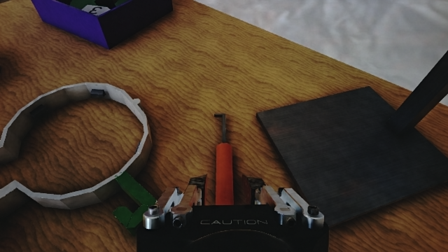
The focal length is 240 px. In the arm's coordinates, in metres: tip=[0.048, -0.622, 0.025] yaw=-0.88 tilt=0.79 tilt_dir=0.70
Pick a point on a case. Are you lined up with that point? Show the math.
Case: pixel (61, 13)
Spot straight below the gripper: (224, 179)
Offset right in the picture ≈ -0.268 m
Offset up in the picture ≈ 0.291 m
Picture right, in the arm's axes = (cos(yaw), sin(yaw)) = (cos(-0.88), sin(-0.88)) = (0.637, -0.771)
Picture up, in the arm's axes = (-sin(yaw), cos(yaw)) = (0.771, 0.637)
Move = offset right × picture right + offset up × picture up = -0.268 × (0.637, -0.771) + 0.291 × (0.771, 0.637) = (0.054, 0.392) m
Target = tip + move = (0.048, -0.622) + (0.054, 0.392) = (0.102, -0.230) m
Length of the move = √(0.054² + 0.392²) = 0.396 m
Lined up (within 0.02 m)? 0.396 ≥ 0.02, so no
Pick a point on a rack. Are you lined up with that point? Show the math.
Rack: pixel (357, 164)
Spot straight below the gripper: (224, 179)
Offset right in the picture ≈ 0.146 m
Offset up in the picture ≈ 0.025 m
Picture right, in the arm's axes = (cos(yaw), sin(yaw)) = (cos(-0.88), sin(-0.88)) = (0.637, -0.771)
Picture up, in the arm's axes = (-sin(yaw), cos(yaw)) = (0.771, 0.637)
Move = offset right × picture right + offset up × picture up = 0.146 × (0.637, -0.771) + 0.025 × (0.771, 0.637) = (0.112, -0.097) m
Target = tip + move = (0.048, -0.622) + (0.112, -0.097) = (0.160, -0.719) m
Length of the move = √(0.112² + (-0.097)²) = 0.148 m
Lined up (within 0.02 m)? 0.148 ≥ 0.02, so no
